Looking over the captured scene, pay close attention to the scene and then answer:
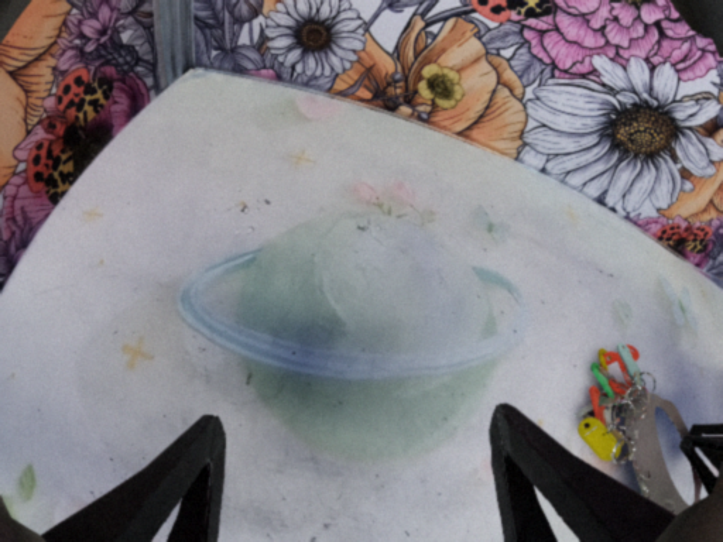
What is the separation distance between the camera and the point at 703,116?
0.26 meters

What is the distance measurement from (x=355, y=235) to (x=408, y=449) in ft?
0.54

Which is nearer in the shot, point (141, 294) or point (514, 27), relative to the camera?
point (141, 294)

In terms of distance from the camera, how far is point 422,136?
368 mm

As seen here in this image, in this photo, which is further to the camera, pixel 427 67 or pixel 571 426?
pixel 427 67

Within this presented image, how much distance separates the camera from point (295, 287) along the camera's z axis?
23.9cm

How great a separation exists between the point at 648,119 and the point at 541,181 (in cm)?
18.7

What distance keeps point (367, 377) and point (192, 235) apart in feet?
0.55

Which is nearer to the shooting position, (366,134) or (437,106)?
(366,134)

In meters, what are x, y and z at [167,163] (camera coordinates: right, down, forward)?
(-0.178, -0.099, 0.270)

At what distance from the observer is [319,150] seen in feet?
1.04

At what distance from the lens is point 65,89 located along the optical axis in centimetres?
21.7

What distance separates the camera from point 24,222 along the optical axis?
222 mm

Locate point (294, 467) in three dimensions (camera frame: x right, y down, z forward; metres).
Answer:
(-0.040, 0.116, 0.178)

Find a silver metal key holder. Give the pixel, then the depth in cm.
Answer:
(605, 443), 20.7 cm

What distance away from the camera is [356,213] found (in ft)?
0.94

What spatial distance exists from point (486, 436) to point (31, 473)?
1.042ft

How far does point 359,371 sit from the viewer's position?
8.58 inches
